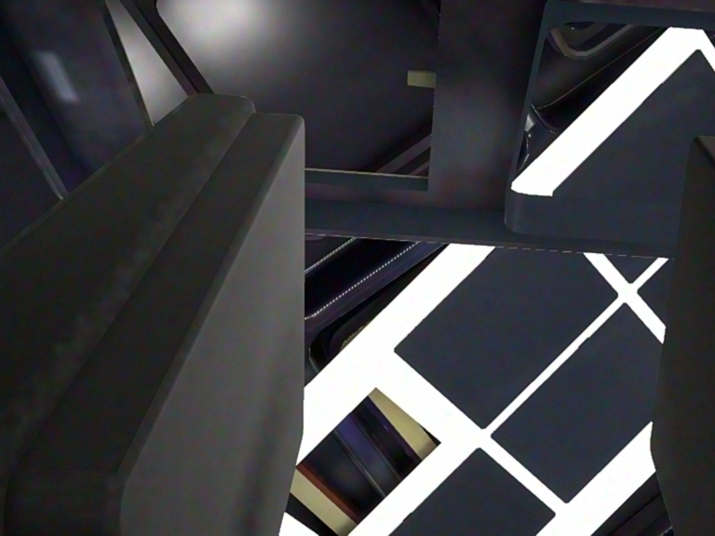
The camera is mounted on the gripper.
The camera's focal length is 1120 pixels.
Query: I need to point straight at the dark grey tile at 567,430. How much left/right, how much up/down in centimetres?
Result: 2.2 right, 9.8 down
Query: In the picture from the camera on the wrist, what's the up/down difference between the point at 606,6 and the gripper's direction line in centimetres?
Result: 1.4 up
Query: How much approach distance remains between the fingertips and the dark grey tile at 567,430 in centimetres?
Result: 14.9
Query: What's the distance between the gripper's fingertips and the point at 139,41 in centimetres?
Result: 14.0
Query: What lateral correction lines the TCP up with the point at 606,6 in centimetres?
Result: 1.0 right
